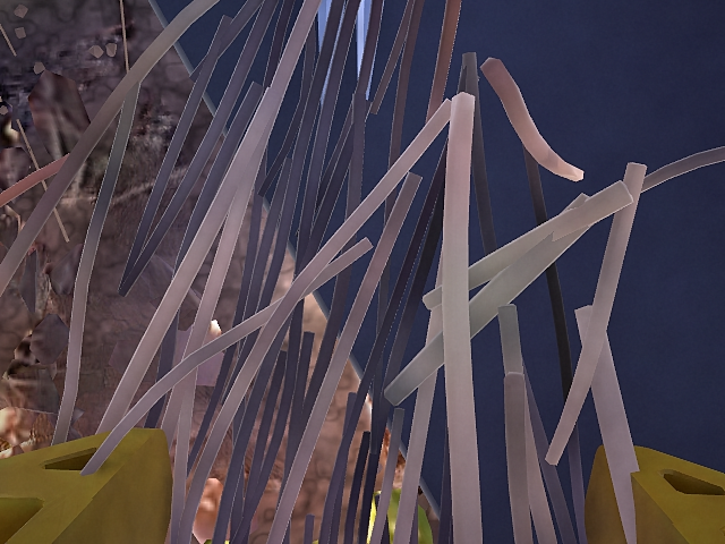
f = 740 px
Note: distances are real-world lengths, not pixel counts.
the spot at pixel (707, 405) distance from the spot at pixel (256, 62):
11 cm.
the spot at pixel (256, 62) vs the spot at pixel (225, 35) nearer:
The spot at pixel (225, 35).
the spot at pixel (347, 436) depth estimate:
10 cm.
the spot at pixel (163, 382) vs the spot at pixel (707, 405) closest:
The spot at pixel (163, 382).
